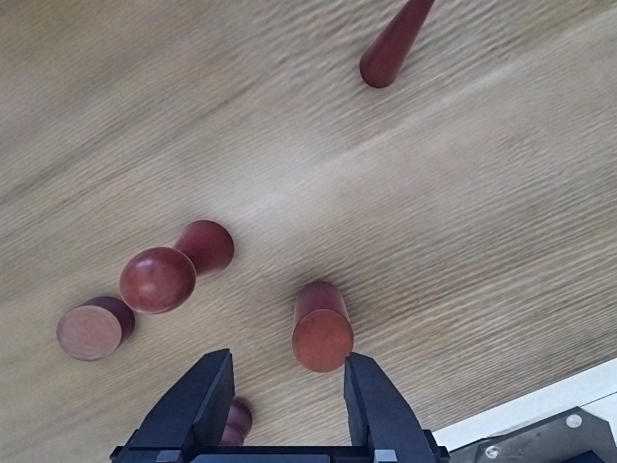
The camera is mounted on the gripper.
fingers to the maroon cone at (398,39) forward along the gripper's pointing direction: 2.8 centimetres.
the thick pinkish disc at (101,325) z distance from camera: 17.1 centimetres.
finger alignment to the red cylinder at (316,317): 1.3 centimetres right, 1.0 centimetres up.
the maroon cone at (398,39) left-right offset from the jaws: 4.8 centimetres right.
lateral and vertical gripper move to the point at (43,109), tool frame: 15.4 centimetres left, 12.7 centimetres up.
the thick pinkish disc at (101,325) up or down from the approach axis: Down.
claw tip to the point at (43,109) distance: 21.1 centimetres.
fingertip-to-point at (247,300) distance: 7.7 centimetres.
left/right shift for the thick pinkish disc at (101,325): 13.1 centimetres left.
